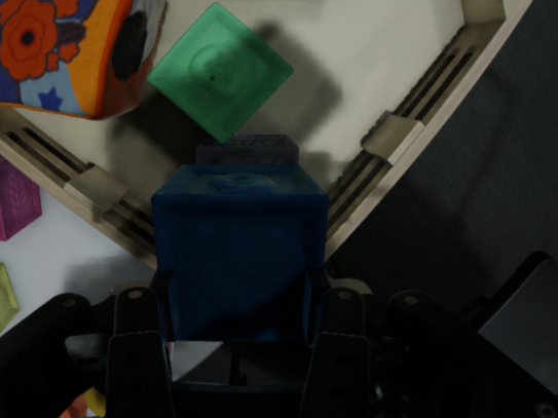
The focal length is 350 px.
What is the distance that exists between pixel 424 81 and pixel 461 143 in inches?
37.20

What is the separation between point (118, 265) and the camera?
25.4cm

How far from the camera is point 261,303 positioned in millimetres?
116

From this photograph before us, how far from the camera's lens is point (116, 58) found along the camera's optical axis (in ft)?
0.462

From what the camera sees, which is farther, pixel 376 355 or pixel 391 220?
pixel 391 220

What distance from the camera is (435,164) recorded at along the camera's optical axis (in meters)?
1.031

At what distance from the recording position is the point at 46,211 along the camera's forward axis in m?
0.233

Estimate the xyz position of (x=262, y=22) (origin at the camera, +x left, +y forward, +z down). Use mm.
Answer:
(8, 202, -121)

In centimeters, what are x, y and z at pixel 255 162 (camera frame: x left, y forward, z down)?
(1.2, 18.1, -2.4)

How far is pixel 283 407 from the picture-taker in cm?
5.9

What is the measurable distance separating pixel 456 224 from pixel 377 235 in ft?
1.002

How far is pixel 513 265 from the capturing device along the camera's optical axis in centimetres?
119.6

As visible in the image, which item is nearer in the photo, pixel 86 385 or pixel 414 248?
pixel 86 385

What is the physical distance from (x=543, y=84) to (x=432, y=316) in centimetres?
137.7

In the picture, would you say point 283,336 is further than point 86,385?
Yes

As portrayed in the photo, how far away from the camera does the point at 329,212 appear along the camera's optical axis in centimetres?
22.5

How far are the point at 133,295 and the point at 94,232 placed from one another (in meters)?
0.188
